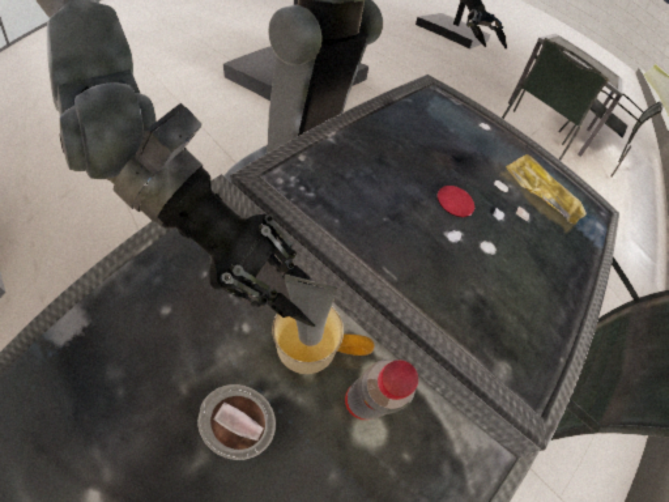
Range to the small pale pink rectangle at (228,416)?
About 15.7 inches.
Range to the red round coaster at (454,195)?
About 27.4 inches.
Range to the point at (335,52)?
About 26.2 inches.
Range to the crumpled yellow sheet at (554,195)?
About 28.8 inches.
